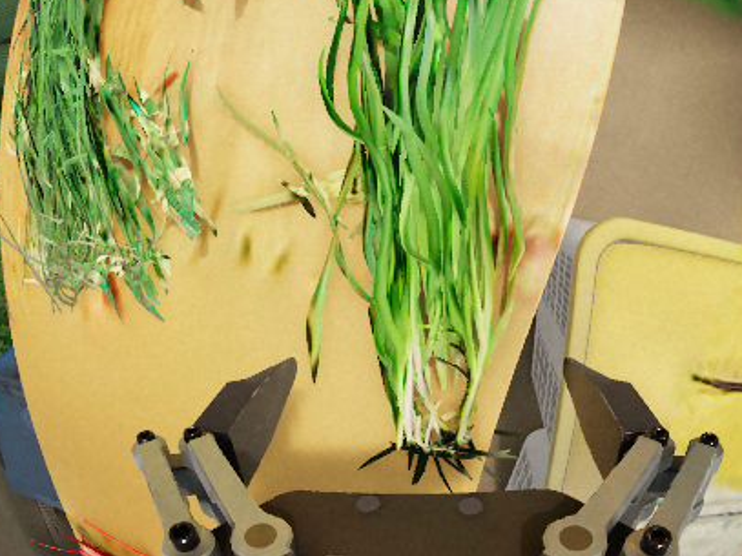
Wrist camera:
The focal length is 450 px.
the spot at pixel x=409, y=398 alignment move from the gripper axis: 14 mm left, 62 mm down.
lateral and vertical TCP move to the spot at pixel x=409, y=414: 14 mm left, 73 mm down.
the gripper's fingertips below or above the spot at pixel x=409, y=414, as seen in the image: Above.
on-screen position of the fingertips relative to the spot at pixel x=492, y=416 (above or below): Above.
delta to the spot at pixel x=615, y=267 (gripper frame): 220 mm right, 56 mm down, 347 mm forward.
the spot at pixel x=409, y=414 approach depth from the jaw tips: 65 mm.
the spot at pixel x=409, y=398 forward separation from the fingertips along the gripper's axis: 66 mm.
